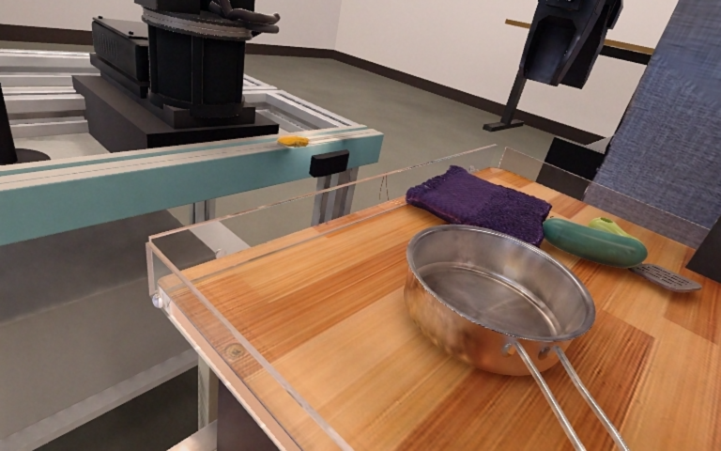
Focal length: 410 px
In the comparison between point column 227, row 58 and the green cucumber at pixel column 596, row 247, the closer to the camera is the green cucumber at pixel column 596, row 247.
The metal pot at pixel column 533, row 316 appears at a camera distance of 24cm.
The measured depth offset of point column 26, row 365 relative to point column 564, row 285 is 18cm.
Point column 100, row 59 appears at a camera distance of 45cm.
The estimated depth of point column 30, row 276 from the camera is 44cm.
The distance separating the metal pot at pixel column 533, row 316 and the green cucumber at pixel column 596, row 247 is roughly 10cm.
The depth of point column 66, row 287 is 44cm.
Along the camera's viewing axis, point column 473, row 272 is 27cm out.
